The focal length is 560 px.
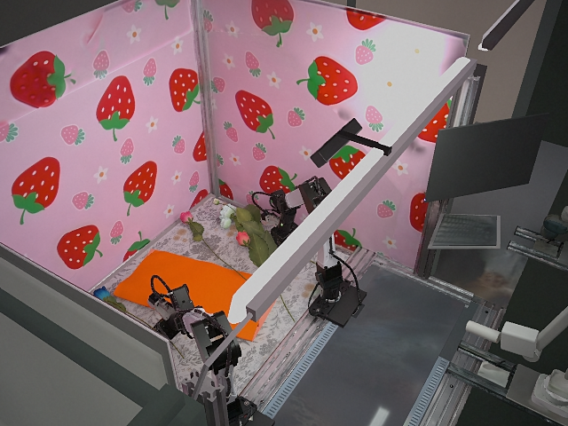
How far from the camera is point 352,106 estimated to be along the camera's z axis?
1911mm

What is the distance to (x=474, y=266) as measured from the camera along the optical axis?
2.19 m

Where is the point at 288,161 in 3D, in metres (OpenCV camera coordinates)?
(0.019, -0.203, 2.221)

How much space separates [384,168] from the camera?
114.0cm

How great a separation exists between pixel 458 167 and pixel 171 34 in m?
1.10

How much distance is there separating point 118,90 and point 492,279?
5.027 feet

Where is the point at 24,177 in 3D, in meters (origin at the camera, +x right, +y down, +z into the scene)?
(-0.786, -0.109, 1.693)

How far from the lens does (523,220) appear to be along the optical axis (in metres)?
2.40

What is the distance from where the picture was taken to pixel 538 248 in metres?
2.23

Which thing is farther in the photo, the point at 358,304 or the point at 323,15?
the point at 358,304

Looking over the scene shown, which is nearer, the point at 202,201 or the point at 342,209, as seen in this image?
the point at 342,209

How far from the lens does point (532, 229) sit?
236.1cm

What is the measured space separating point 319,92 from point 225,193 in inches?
31.50

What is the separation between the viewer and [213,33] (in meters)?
2.08

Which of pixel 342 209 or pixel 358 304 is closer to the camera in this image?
pixel 342 209

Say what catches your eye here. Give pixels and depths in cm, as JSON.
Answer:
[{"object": "pink fake flower", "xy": [197, 227], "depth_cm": 232.3}]

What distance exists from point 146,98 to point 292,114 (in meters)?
0.53

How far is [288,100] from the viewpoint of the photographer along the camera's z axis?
205.0 cm
